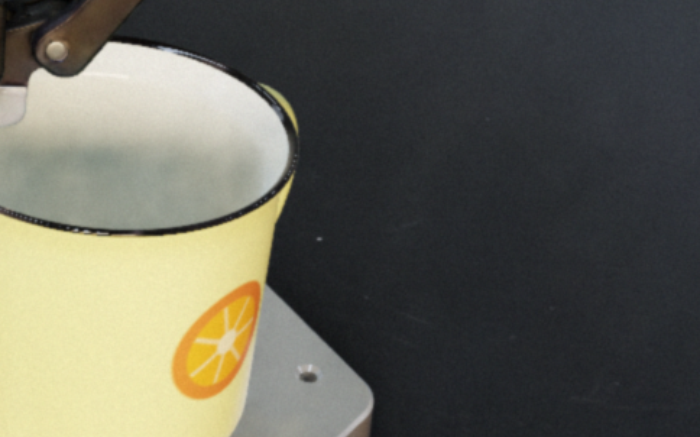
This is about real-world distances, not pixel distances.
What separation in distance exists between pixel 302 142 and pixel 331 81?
4.5 centimetres

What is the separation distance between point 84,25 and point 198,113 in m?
0.074

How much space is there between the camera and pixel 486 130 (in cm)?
82.0

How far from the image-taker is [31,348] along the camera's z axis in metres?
0.546

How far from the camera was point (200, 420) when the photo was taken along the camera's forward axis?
0.573 meters

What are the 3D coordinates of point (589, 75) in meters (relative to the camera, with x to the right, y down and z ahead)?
(0.090, -0.053, 0.859)

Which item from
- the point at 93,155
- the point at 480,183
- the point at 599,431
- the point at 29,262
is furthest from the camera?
the point at 480,183

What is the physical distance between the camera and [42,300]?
0.538 metres

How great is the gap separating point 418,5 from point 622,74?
8.7 cm

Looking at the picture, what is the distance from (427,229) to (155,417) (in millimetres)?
220

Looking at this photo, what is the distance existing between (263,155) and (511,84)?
11.23 inches

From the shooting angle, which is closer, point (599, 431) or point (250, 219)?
point (250, 219)

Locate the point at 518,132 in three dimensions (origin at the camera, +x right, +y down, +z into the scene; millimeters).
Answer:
(60, -31, 821)

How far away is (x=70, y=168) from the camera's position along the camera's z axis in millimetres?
614

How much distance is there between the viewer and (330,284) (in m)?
0.733

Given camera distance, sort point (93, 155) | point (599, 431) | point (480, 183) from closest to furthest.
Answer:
point (93, 155), point (599, 431), point (480, 183)

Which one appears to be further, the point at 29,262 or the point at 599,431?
the point at 599,431

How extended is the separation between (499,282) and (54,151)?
0.615ft

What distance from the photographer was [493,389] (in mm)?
694

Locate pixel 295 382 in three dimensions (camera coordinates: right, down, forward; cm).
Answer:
(-1.6, 4.7, 65.6)

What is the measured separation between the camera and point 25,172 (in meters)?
0.609

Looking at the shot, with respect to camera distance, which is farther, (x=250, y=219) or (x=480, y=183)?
(x=480, y=183)

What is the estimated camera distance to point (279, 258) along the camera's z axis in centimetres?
74.2
